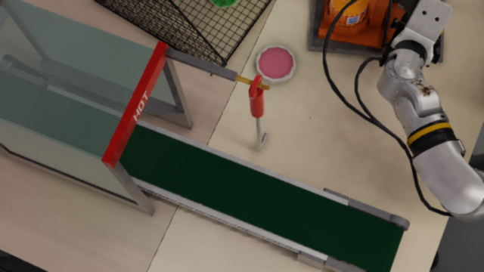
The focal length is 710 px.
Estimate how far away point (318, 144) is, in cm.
116.6
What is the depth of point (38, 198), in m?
1.158
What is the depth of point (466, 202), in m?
0.905
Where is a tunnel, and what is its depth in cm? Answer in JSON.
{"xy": [65, 94], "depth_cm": 89.8}
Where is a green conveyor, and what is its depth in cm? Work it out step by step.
Location: (268, 206)
Edges: (248, 233), (272, 170)
Apparent span = sqrt((272 - 248)**2 + (233 - 170)**2) = 67 px
Physical span ~ 10.1 cm
Distance = focal length * physical span / apparent span = 710 * 10.1 / 67 = 107.0 cm
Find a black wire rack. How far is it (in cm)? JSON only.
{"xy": [101, 4], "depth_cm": 125.7}
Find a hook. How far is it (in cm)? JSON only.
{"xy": [254, 93], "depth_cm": 87.7}
